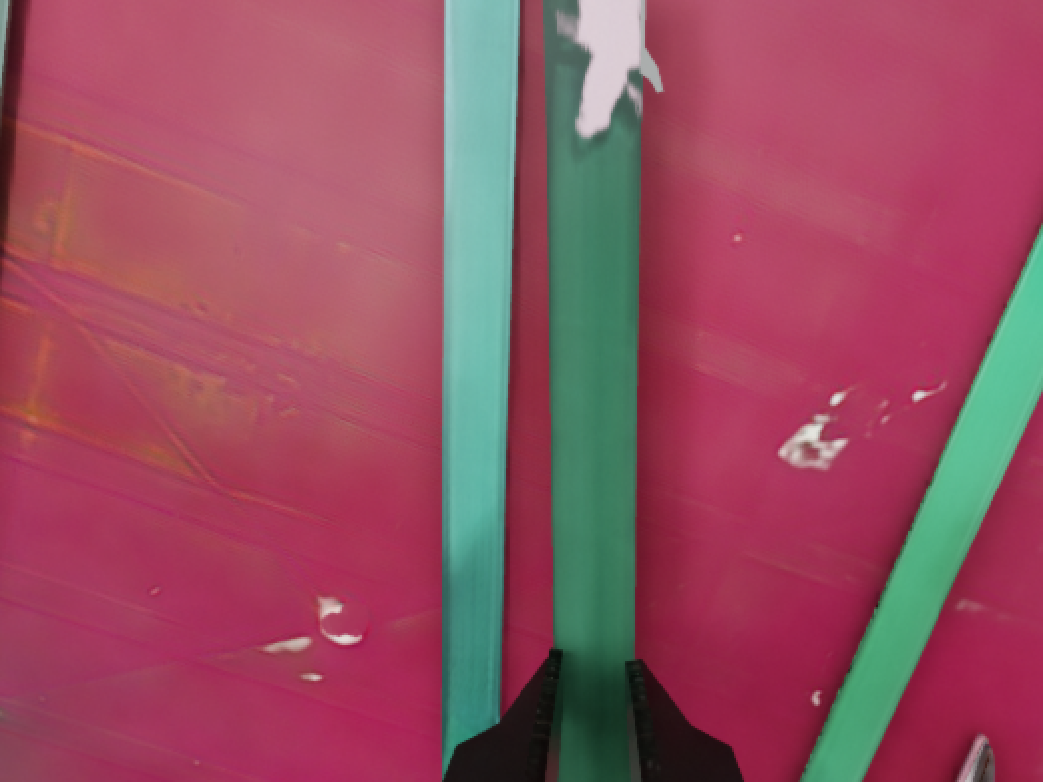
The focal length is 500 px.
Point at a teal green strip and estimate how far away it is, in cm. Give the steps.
Position in the image: (492, 130)
Edge pixels: (442, 375), (507, 376)
Size in the image = √((507 − 442)² + (376 − 375)²) = 65 px
Physical size ≈ 1.6 cm
Depth = focal length × physical size / size in the image = 500 × 1.6 / 65 = 12.3 cm
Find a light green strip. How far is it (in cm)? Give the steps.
Position in the image: (972, 482)
Edge pixels: (929, 482), (988, 509)
Size in the image = √((988 − 929)² + (509 − 482)²) = 65 px
Physical size ≈ 1.7 cm
Depth = focal length × physical size / size in the image = 500 × 1.7 / 65 = 13.1 cm
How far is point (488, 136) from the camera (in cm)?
11.3
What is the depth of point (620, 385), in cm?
9.4
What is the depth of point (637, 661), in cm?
10.1
